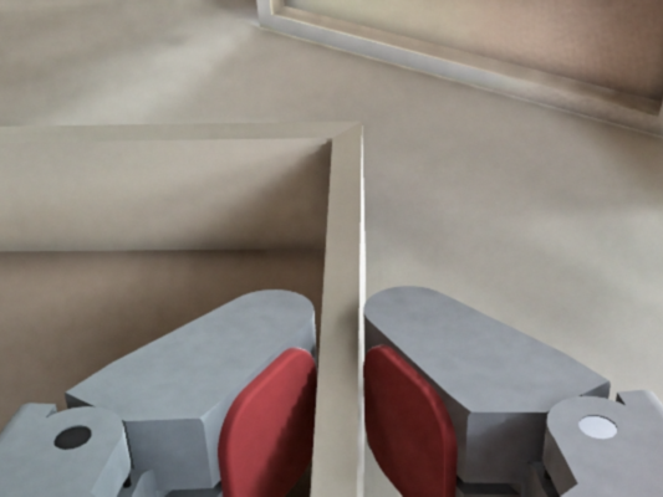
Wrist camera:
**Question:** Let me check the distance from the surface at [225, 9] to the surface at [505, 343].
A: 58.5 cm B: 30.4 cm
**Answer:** B

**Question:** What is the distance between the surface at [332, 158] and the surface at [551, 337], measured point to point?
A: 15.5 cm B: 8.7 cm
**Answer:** B

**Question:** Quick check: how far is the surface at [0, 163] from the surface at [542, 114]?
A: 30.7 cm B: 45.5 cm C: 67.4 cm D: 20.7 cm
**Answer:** D

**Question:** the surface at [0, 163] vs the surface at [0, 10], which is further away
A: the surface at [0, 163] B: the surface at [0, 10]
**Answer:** B

